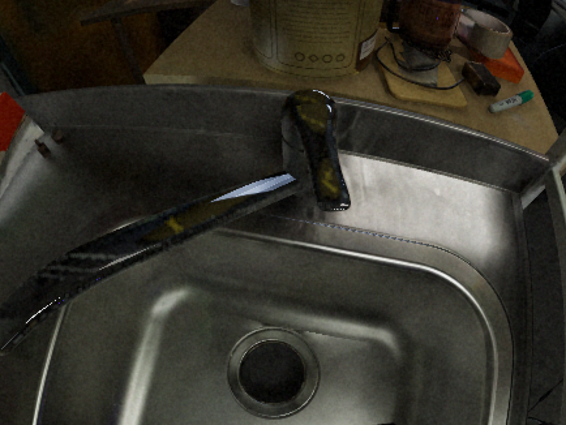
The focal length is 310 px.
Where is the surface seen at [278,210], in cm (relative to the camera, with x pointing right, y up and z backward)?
(-0.4, 0.2, -28.9)

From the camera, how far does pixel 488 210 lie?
28.3 centimetres

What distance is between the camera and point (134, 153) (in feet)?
1.102

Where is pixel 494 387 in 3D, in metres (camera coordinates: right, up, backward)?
(0.185, -0.148, -0.193)

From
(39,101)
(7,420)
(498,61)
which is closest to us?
(7,420)

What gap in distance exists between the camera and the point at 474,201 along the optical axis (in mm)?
289

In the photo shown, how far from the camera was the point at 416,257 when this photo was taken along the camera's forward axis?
258 mm

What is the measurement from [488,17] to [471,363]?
1.791ft

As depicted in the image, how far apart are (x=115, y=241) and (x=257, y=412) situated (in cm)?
28.9

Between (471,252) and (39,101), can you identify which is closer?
(471,252)

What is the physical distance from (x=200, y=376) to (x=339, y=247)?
0.249 metres

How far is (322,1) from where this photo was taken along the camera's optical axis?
281 millimetres

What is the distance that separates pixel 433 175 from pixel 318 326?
0.230 meters

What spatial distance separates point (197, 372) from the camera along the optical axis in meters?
0.348

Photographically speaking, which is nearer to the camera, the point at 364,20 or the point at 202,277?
the point at 364,20

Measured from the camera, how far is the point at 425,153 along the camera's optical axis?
0.962ft

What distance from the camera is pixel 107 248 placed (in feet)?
0.502
